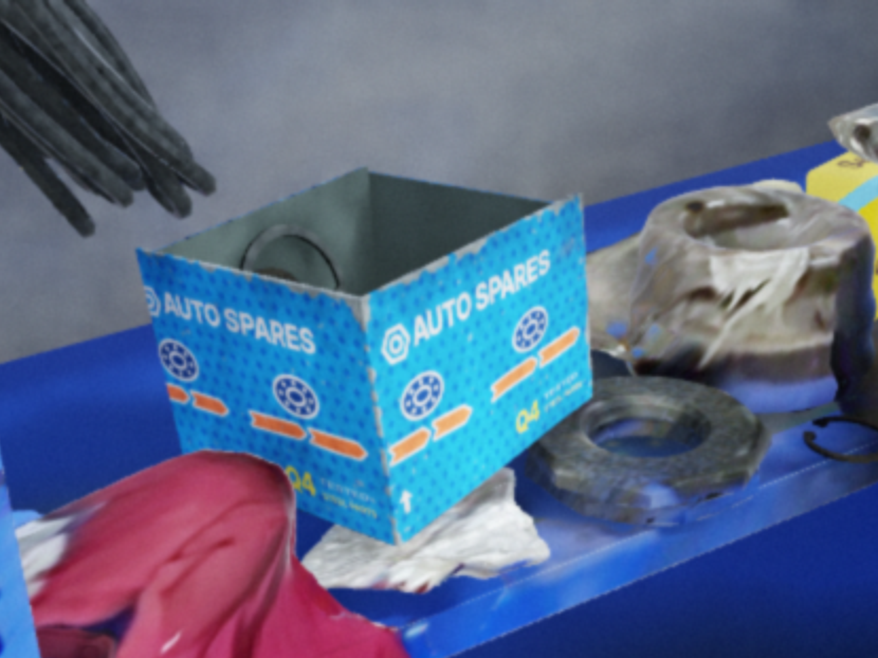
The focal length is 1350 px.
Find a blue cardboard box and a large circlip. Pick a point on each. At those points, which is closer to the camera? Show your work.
Blue cardboard box: at (474, 364), depth ≈ 57.5 cm
Large circlip: at (295, 231), depth ≈ 66.2 cm
Comparison: 57.5 < 66.2
Closer to the camera: blue cardboard box
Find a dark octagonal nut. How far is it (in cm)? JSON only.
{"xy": [595, 466], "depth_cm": 64.7}
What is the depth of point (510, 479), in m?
0.633
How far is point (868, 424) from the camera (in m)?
0.716
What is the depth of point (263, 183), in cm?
98.5
